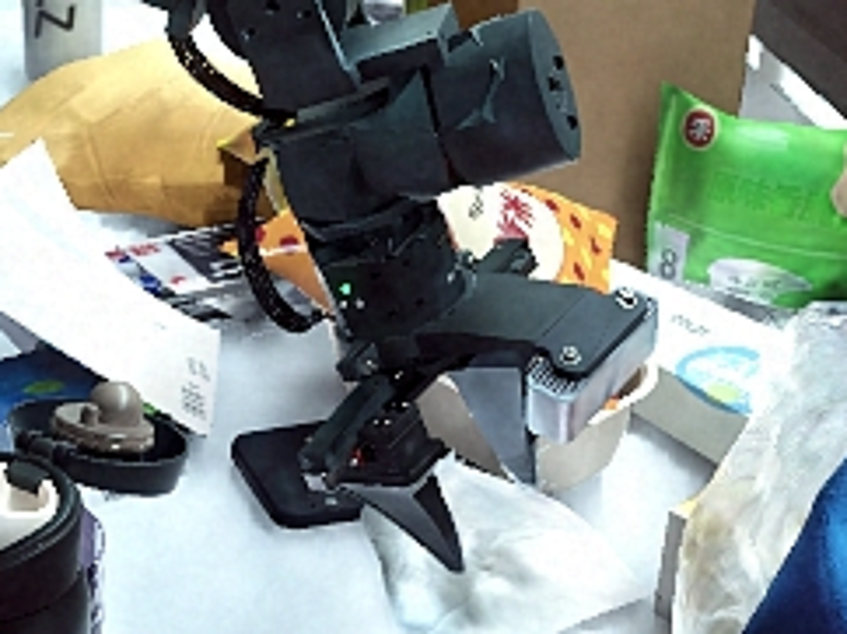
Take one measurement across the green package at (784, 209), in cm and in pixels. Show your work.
Physical size ≈ 10.9 cm
Opposite edges: (765, 304), (802, 126)
Size in pixels = √((802 - 765)² + (304 - 126)²) = 182 px
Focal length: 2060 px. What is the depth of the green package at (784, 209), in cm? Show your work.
Depth = focal length · physical size / size in pixels = 2060 · 10.9 / 182 = 123.4 cm
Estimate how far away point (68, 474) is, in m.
0.67
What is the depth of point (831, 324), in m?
0.95
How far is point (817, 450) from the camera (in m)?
0.87
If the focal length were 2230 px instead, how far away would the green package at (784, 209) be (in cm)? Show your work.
Depth = focal length · physical size / size in pixels = 2230 · 10.9 / 182 = 133.6 cm
